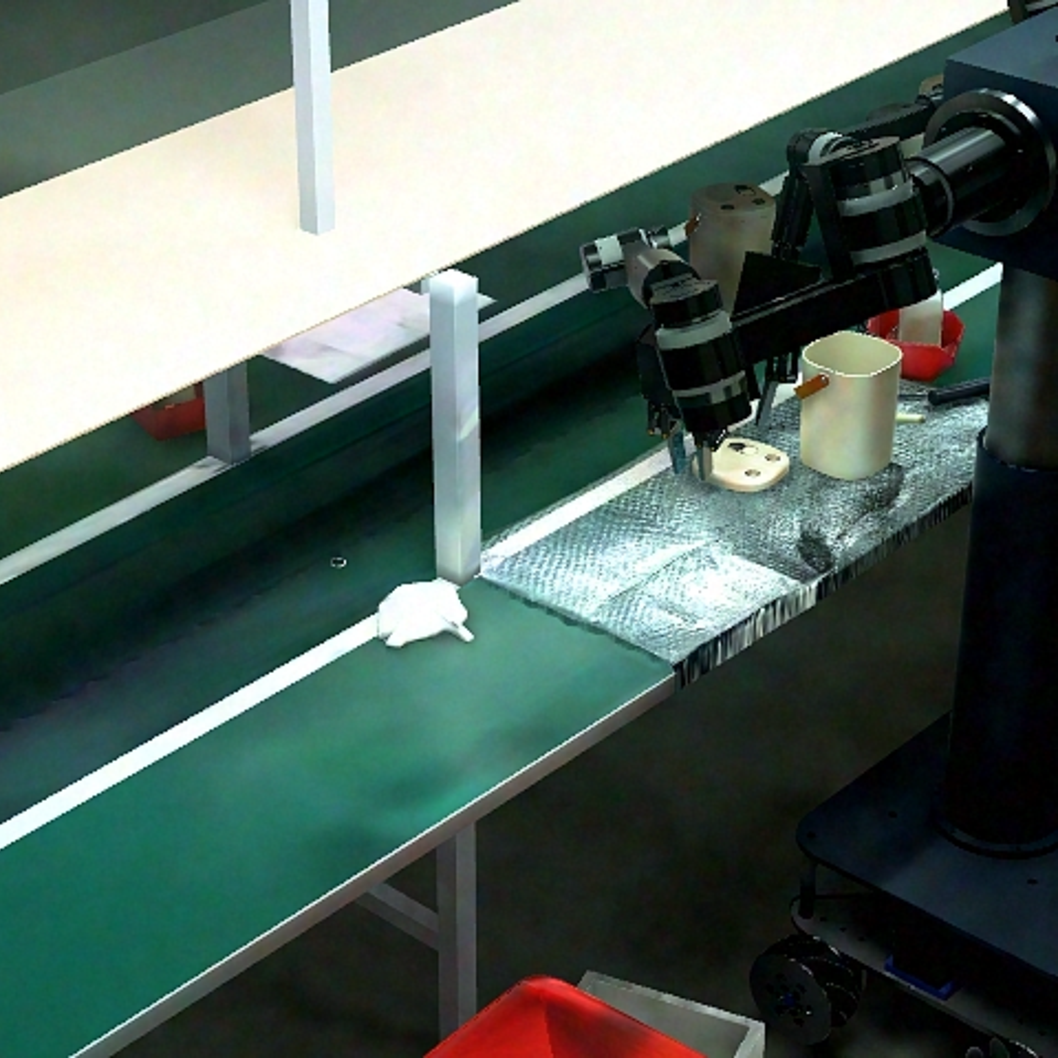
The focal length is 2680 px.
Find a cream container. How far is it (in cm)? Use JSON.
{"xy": [840, 422], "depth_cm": 340.1}
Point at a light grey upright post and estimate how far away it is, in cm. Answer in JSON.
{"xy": [455, 510], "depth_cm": 320.9}
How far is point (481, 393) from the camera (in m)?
3.730
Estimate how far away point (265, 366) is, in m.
3.795
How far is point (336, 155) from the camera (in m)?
3.407
